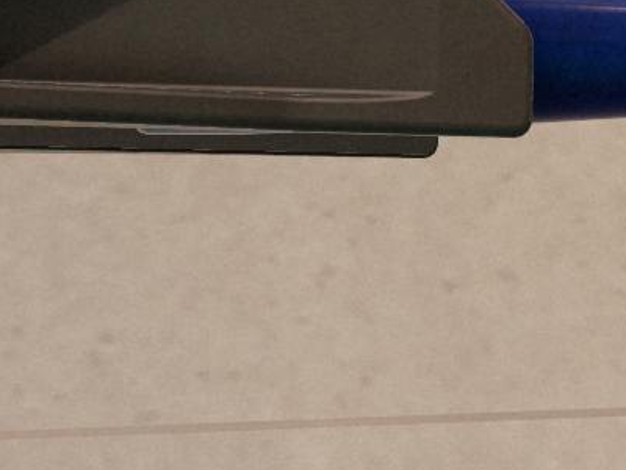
farther object (the spot at pixel (232, 151) | the spot at pixel (176, 41)): The spot at pixel (232, 151).
measured depth of the spot at pixel (457, 22): 0.362 meters.
d(the spot at pixel (598, 296), the spot at pixel (176, 41)): 0.579 meters.
the spot at pixel (598, 296) range from camera: 0.926 meters.
